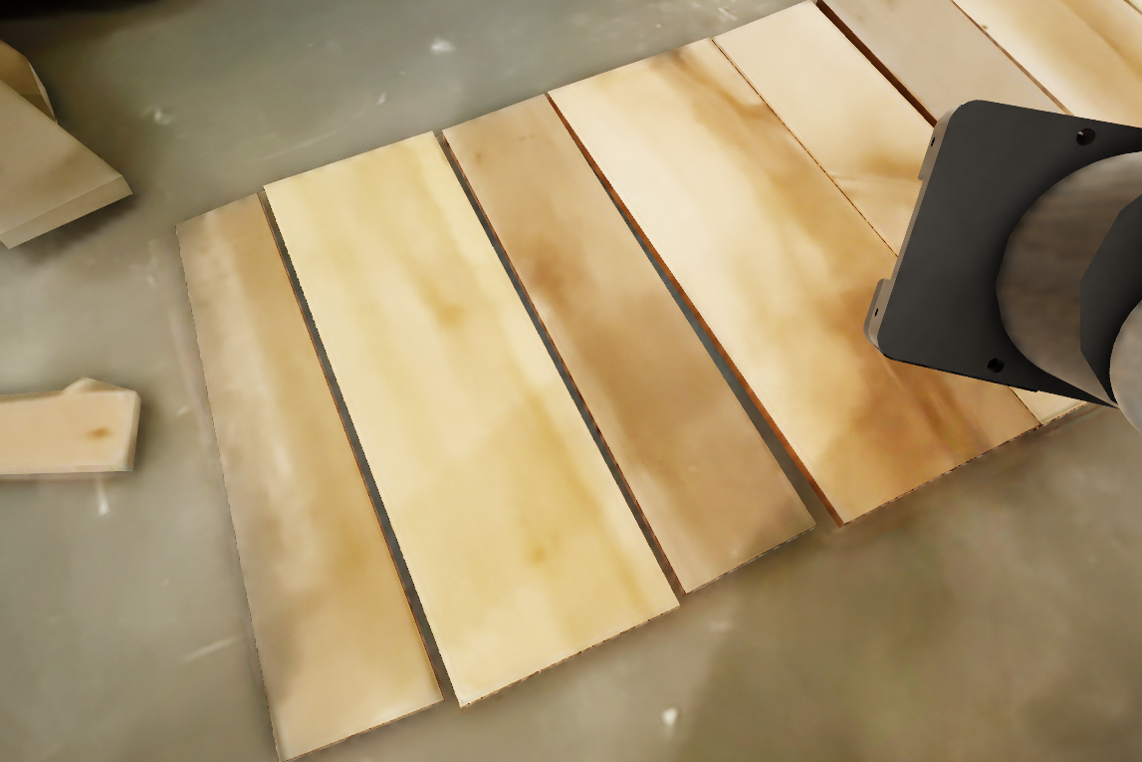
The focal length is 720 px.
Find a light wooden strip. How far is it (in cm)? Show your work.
Pixel: (59, 438)
Opposite edges: (36, 392), (38, 473)
Span in the image = √((38 - 36)² + (473 - 392)²) = 81 px
Real span ≈ 3.0 cm
Distance = focal length × real span / span in the image = 720 × 3.0 / 81 = 26.7 cm
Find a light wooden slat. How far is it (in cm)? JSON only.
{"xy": [839, 98], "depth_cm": 31.1}
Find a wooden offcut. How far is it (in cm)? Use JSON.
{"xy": [7, 189], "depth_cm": 27.1}
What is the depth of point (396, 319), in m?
0.27
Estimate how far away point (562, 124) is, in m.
0.31
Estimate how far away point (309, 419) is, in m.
0.25
